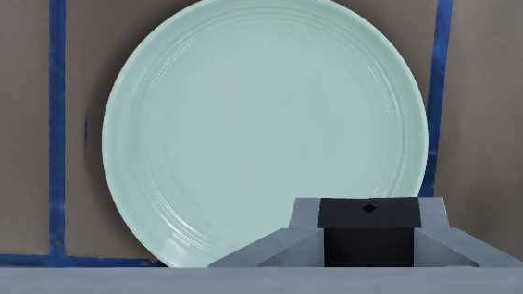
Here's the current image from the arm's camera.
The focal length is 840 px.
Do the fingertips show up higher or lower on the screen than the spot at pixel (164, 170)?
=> lower
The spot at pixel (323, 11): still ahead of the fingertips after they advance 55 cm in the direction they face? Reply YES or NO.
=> NO
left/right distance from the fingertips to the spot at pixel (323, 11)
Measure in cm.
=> 3.0 cm to the left
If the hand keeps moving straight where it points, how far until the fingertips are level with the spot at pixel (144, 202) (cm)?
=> 33.7 cm
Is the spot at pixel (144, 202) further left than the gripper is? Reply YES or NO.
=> YES
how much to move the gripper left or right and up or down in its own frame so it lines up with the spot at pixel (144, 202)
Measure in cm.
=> 14.3 cm to the left, then 13.7 cm down
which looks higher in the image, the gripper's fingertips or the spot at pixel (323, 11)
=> the spot at pixel (323, 11)
